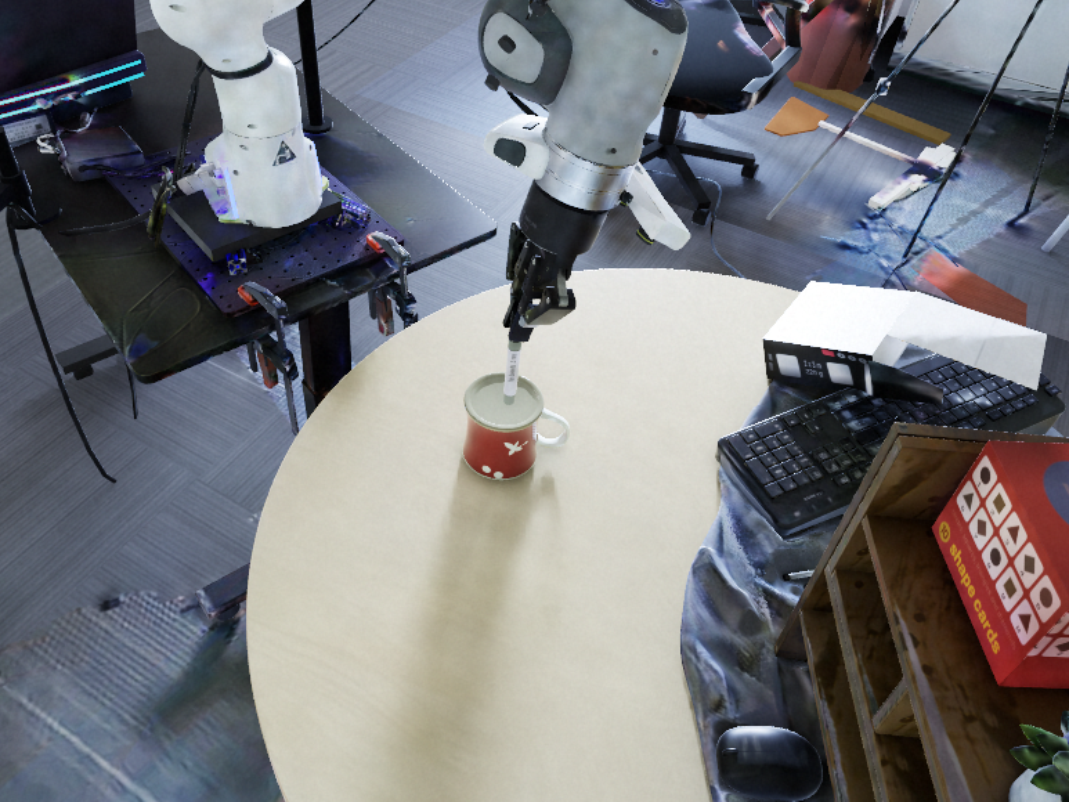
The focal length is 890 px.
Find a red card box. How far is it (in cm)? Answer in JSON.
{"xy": [1014, 549], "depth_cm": 61.3}
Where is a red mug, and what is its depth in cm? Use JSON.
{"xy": [494, 436], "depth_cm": 102.8}
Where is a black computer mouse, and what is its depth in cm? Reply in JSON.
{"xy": [758, 775], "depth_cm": 81.2}
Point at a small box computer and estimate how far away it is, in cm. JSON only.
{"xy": [107, 143], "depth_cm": 150.9}
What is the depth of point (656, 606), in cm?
96.4
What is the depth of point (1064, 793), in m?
0.51
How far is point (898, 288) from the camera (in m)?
2.54
